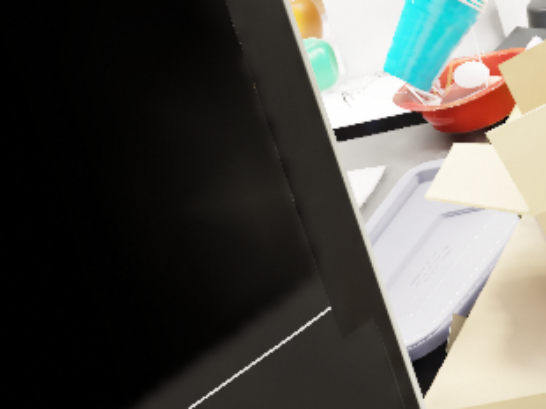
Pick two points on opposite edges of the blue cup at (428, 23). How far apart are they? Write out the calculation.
True size ≈ 7.6 cm
Edge pixels: (403, 6), (457, 43)
Apparent size = √((457 - 403)² + (43 - 6)²) = 65 px
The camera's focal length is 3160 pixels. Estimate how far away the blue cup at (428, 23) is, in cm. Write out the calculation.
Distance from the camera = focal length · true size / apparent size = 3160 · 7.6 / 65 = 369.5 cm
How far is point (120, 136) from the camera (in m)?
2.101
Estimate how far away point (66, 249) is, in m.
2.151
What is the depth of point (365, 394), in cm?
213.6
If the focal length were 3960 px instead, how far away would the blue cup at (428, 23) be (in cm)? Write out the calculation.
Distance from the camera = focal length · true size / apparent size = 3960 · 7.6 / 65 = 463.0 cm
